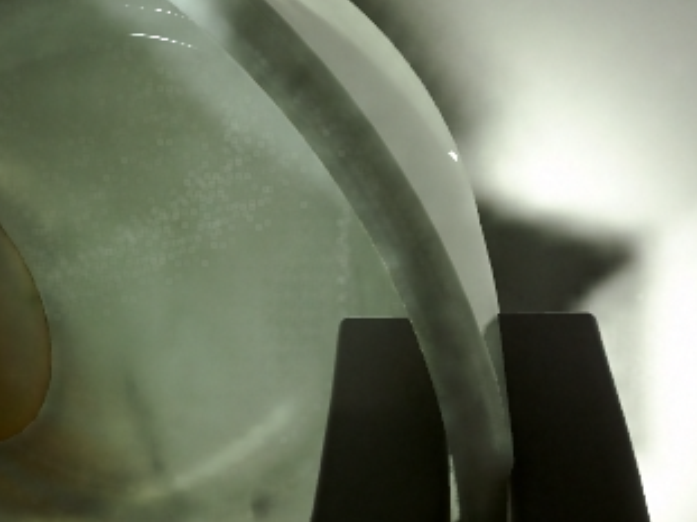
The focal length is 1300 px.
Camera-to-surface at [411, 52] range?
14.2cm.
Given the surface at [294, 238] and the surface at [561, 493], return the one farther from the camera.
The surface at [294, 238].
please estimate depth for the surface at [595, 301]
14.5cm.
Does the gap between the lens and the surface at [350, 312] exceed 7cm?
Yep.
What is the distance between the camera and the surface at [227, 325]?
14.0cm.
How far off is the surface at [128, 274] from whoever took this picture?
14.1cm.
If you measured straight from the surface at [294, 238] to the surface at [561, 493] with a ruler, what would you get?
7.2cm.
